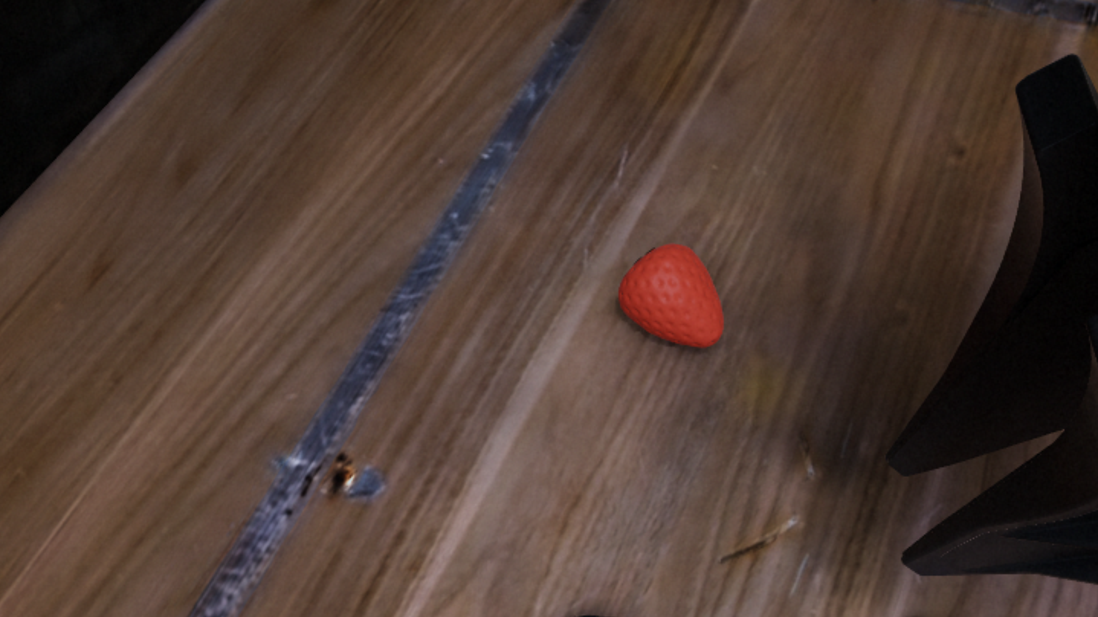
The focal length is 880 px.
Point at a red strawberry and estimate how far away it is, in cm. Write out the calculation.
Location: (671, 297)
Opposite edges: (637, 259), (717, 340)
Apparent size = sqrt((717 - 637)^2 + (340 - 259)^2) = 114 px
Actual size ≈ 5.2 cm
Distance = focal length * actual size / apparent size = 880 * 5.2 / 114 = 40.1 cm
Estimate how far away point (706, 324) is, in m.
0.396
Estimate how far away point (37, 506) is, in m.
0.419
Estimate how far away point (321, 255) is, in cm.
47.5
